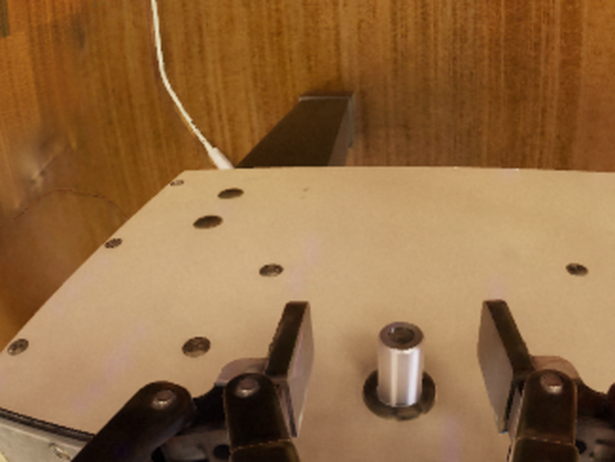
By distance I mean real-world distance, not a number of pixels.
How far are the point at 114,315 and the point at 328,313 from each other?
0.110 meters

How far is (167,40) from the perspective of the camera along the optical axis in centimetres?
91.0

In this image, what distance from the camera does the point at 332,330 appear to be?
191mm

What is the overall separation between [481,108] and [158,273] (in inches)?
32.11

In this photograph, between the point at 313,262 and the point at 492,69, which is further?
the point at 492,69

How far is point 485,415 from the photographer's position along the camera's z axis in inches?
5.43

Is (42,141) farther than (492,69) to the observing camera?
Yes

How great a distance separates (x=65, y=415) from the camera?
0.153 m

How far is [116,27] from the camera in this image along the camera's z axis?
911 millimetres

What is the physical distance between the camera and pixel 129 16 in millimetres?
895

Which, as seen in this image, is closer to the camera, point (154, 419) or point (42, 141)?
point (154, 419)

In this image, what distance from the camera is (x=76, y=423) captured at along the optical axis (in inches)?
5.88

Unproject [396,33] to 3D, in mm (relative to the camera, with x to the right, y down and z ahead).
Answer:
(169, -401, 829)

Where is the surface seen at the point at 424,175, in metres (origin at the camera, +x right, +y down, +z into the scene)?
(0.096, -0.046, 0.357)

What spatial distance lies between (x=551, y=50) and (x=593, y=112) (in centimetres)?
17.5

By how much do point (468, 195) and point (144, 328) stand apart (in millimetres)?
237

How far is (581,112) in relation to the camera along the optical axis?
2.697ft

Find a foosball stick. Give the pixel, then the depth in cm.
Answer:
[405,337], 14.2 cm
